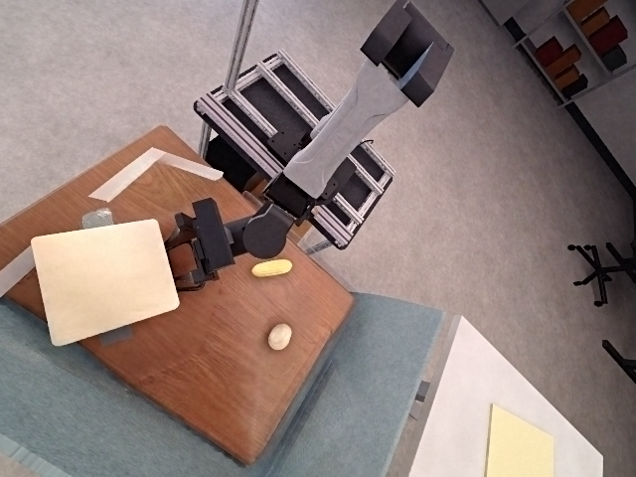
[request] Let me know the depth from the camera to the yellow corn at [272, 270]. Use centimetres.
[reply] 58.2 centimeters
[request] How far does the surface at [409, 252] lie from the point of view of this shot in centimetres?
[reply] 175.5 centimeters
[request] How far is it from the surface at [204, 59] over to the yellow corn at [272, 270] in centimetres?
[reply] 140.4 centimeters
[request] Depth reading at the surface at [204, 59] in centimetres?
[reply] 142.2 centimeters
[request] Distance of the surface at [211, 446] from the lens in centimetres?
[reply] 48.9 centimeters
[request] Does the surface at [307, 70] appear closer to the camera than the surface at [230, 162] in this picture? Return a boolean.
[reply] false
